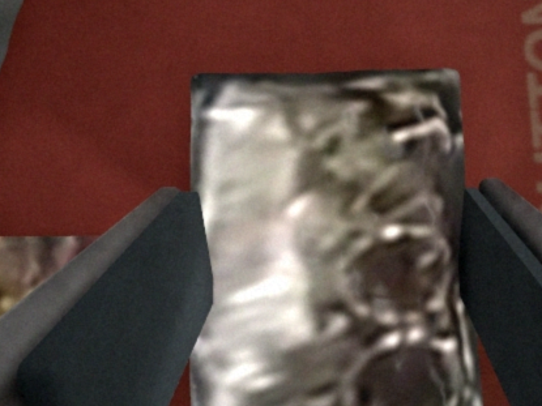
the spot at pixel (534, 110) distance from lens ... 102 mm
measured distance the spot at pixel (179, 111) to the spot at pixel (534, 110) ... 90 mm
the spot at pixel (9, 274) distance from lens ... 115 mm
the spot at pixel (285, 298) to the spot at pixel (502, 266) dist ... 37 mm
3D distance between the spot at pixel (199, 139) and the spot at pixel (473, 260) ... 56 mm
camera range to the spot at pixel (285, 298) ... 78 mm
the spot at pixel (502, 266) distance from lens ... 54 mm
